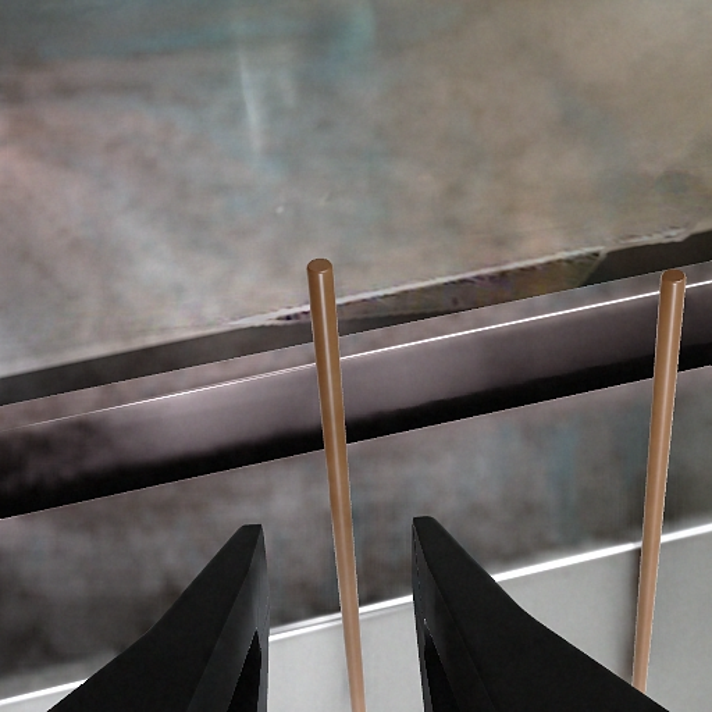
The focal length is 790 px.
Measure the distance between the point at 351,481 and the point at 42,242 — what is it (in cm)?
13.6

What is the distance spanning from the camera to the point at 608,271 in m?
0.200

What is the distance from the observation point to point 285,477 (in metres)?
0.160

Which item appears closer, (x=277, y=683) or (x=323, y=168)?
(x=277, y=683)

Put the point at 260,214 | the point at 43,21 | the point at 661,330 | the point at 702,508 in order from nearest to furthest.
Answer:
the point at 661,330 → the point at 702,508 → the point at 260,214 → the point at 43,21

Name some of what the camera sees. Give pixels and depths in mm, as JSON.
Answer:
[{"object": "skewer", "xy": [335, 447], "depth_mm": 104}]

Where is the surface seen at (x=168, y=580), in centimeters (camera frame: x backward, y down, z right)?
(-14.4, 4.1, -3.4)

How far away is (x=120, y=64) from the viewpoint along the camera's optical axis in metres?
0.334

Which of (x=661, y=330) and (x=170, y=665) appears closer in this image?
(x=170, y=665)

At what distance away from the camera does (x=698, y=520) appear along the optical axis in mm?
144

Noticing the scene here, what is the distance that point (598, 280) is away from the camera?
198 millimetres

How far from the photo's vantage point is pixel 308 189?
0.244 meters

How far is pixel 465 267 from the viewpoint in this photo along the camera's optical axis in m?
0.208

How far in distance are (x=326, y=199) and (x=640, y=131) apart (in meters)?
0.102

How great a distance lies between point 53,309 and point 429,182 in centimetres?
11.4

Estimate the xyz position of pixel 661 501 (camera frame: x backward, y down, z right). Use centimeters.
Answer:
(-12.8, 2.3, 4.9)

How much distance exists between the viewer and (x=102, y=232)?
0.238 metres

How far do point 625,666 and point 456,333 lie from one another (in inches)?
3.28
